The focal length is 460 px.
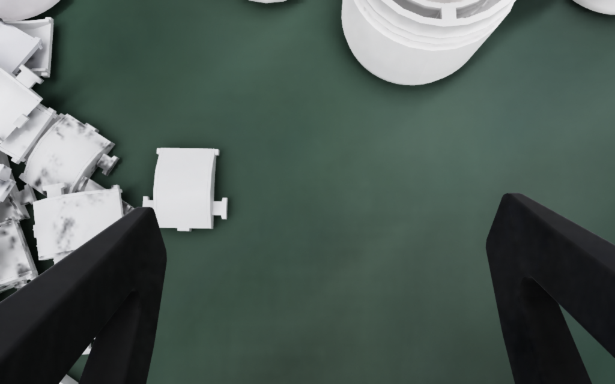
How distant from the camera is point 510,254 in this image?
0.259 feet

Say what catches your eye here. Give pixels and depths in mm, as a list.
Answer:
- white bracket cap [174, 168]: 167 mm

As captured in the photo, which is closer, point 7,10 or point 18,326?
point 18,326

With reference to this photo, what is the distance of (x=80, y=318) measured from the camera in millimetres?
58

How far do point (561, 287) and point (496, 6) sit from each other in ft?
0.303

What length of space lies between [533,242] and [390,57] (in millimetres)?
96

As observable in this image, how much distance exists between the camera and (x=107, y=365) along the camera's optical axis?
0.073 metres

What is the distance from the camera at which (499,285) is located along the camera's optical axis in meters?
0.083

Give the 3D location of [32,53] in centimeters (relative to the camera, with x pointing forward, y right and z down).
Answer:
(16.8, -10.1, -5.1)

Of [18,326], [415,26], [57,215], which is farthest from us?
[57,215]

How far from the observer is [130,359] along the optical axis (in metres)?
0.074

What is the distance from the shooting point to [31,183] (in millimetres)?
170

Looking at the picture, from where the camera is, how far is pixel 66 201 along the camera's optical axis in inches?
6.17

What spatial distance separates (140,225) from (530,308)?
0.066 m

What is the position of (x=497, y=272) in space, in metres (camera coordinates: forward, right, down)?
(0.084, 0.035, 0.015)

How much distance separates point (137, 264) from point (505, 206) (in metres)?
0.064

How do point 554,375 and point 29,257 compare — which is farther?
point 29,257

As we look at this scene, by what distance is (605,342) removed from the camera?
0.055 m
